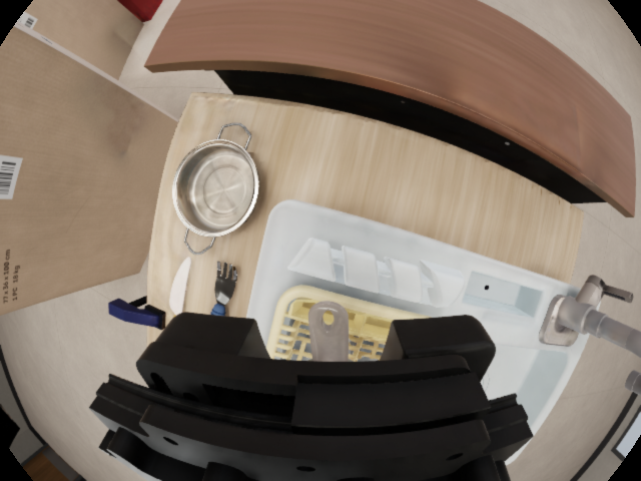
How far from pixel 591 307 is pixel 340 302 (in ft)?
0.768

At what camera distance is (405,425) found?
27 millimetres

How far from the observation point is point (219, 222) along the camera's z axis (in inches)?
10.78

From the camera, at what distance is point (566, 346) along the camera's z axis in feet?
0.565

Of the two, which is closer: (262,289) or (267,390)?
(267,390)

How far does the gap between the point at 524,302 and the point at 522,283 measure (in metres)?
0.046

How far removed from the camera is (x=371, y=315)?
7.12 inches

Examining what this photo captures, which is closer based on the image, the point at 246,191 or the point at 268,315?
the point at 268,315

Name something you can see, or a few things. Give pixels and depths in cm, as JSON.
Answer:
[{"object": "grey faucet", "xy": [576, 316], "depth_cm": 14.4}, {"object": "toy knife", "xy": [175, 302], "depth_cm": 28.1}, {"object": "silver metal pot", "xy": [209, 191], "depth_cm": 27.1}, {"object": "blue handled fork", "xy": [220, 289], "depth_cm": 27.7}]

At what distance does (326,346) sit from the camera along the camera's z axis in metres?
0.131

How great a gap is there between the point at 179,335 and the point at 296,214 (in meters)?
0.147

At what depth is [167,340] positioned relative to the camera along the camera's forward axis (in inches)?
1.61

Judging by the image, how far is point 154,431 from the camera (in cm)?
2.4

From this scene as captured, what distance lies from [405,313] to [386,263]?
41 millimetres

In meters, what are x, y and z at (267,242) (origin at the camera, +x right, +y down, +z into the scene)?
(-0.039, 0.001, 0.188)

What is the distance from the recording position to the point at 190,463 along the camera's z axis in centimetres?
2.9

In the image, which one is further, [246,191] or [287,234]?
[246,191]

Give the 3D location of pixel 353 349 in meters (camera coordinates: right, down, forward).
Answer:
(0.026, 0.088, 0.195)
